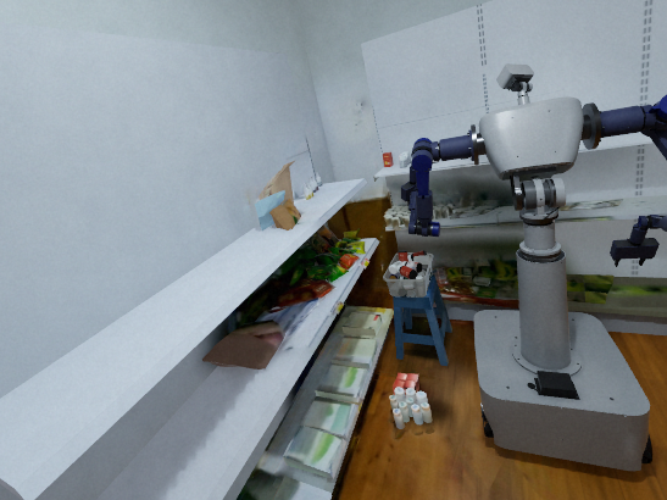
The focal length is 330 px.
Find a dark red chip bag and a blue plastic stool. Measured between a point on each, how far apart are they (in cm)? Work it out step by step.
Dark red chip bag: pixel (295, 296), depth ≈ 156.5 cm
Blue plastic stool: pixel (404, 303), depth ≈ 193.0 cm
Offset in the image plane ≈ 62.5 cm
Depth offset = 193.0 - 156.5 = 36.5 cm
Distance = √(offset in the image plane² + depth offset²) = √(62.5² + 36.5²) = 72.4 cm
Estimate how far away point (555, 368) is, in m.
1.353
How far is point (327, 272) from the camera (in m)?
1.722
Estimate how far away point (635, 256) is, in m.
1.502
